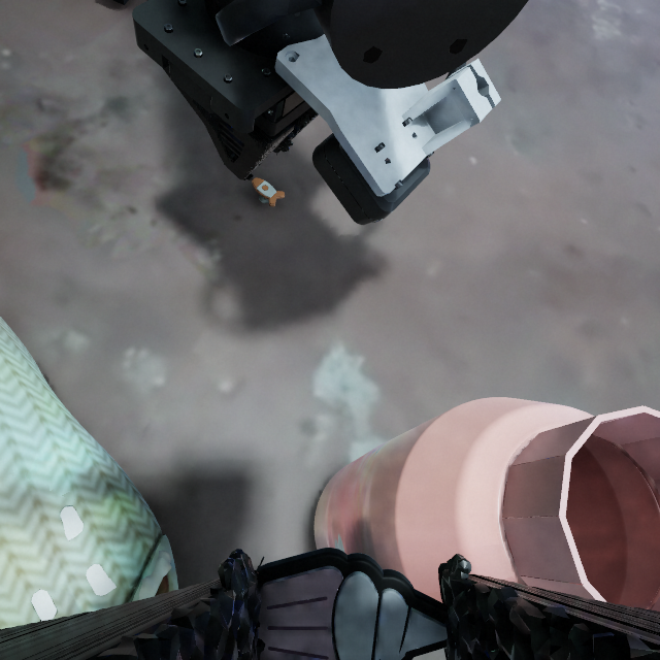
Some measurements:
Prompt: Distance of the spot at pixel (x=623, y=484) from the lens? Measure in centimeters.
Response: ~15.8 cm

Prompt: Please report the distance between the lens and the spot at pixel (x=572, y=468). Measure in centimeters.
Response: ~18.1 cm

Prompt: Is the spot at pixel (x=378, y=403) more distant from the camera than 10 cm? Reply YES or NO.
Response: YES

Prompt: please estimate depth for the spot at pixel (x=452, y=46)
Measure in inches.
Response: ~5.5 in

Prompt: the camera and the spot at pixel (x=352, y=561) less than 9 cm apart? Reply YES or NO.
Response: YES

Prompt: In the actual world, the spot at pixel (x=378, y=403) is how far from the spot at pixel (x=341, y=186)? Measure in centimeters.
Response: ~14.5 cm

